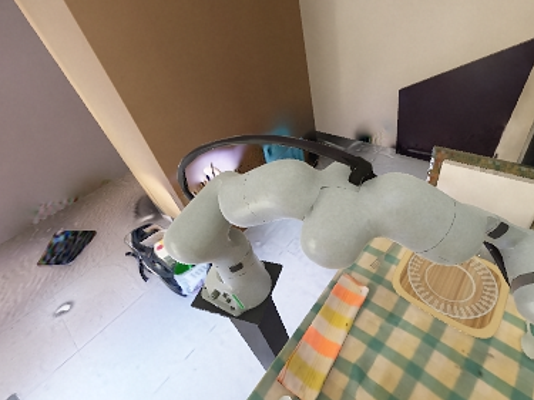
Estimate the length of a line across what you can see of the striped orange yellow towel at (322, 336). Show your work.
Actual size ≈ 9.6 cm
Endpoints: (309, 328), (341, 348)
Apparent size = √((341 - 309)² + (348 - 328)²) = 38 px
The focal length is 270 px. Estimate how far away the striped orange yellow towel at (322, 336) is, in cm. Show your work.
Depth = focal length · actual size / apparent size = 270 · 9.6 / 38 = 68.2 cm
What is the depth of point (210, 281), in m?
0.800
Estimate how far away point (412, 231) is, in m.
0.396
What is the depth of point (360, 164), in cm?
45.2
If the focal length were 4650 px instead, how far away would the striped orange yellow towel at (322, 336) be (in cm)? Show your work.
Depth = focal length · actual size / apparent size = 4650 · 9.6 / 38 = 1174.7 cm
